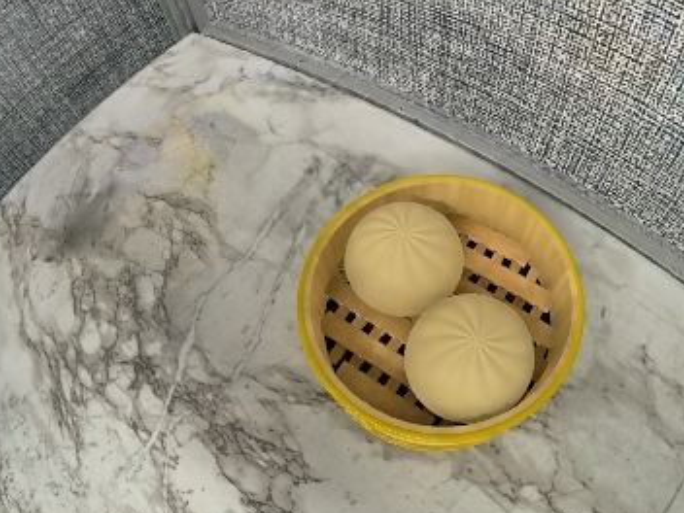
Prompt: What's the depth of the surface at column 677, row 420 in this frame?
Response: Approximately 231 mm.

Prompt: distance from camera to the surface at column 193, row 236?
Response: Approximately 364 mm.

Prompt: Out of the surface at column 506, row 311 and the surface at column 578, row 220, which is closer in?
Response: The surface at column 506, row 311.

Prompt: Distance of the surface at column 150, row 34 from the lens?
Response: Approximately 565 mm.

Prompt: The surface at column 224, row 185 and the surface at column 271, row 53: which one is nearer to the camera?
Response: The surface at column 224, row 185.

